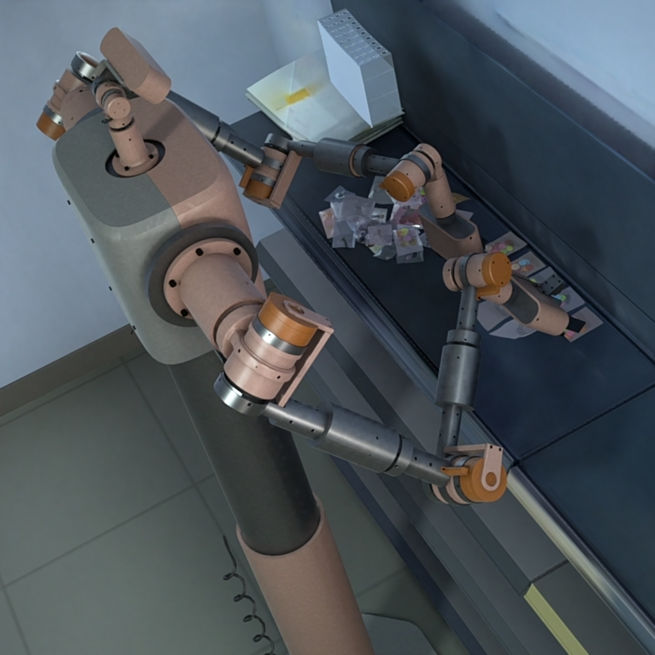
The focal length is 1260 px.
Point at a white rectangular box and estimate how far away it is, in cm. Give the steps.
Position in the image: (358, 60)
Edge pixels: (348, 10), (373, 125)
Size in the image = sqrt((373 - 348)^2 + (125 - 10)^2) = 118 px
True size ≈ 25.4 cm
Distance from the camera = focal length * true size / size in the image = 1260 * 25.4 / 118 = 271.2 cm
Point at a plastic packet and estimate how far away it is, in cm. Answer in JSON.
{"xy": [362, 208], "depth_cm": 249.5}
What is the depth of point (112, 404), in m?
3.923
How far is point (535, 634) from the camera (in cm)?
255.2
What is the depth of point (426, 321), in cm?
227.3
